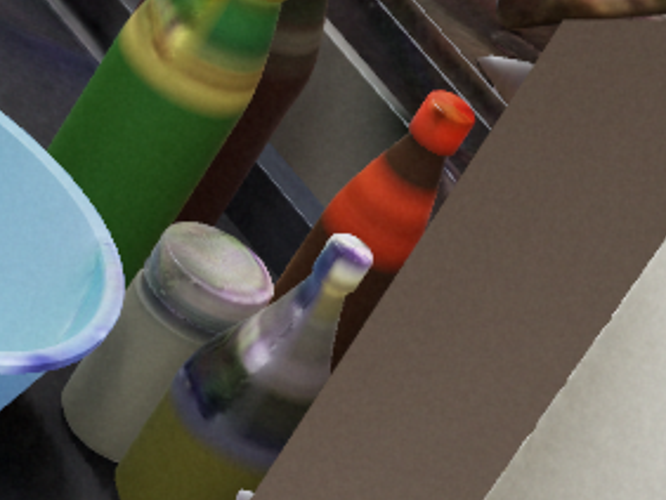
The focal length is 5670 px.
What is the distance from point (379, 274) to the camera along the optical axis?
2.902 meters

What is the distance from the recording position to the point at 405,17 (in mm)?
3178

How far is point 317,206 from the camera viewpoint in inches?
122.43

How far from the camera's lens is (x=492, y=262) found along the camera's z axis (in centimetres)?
142.8

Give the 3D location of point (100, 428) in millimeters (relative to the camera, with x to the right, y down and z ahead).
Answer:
(-117, 90, 2858)

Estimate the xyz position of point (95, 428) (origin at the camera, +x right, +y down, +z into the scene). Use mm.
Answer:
(-120, 90, 2859)

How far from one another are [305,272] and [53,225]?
0.145m

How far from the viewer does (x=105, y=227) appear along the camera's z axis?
9.296ft

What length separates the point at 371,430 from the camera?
1.453 m

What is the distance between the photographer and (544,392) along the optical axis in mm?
1495

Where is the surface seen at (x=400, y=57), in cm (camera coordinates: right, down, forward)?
(3.7, -10.7, 314.0)

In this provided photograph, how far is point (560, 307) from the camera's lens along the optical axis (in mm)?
1467

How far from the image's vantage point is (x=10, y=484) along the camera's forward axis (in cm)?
280.7

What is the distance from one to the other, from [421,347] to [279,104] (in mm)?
1543
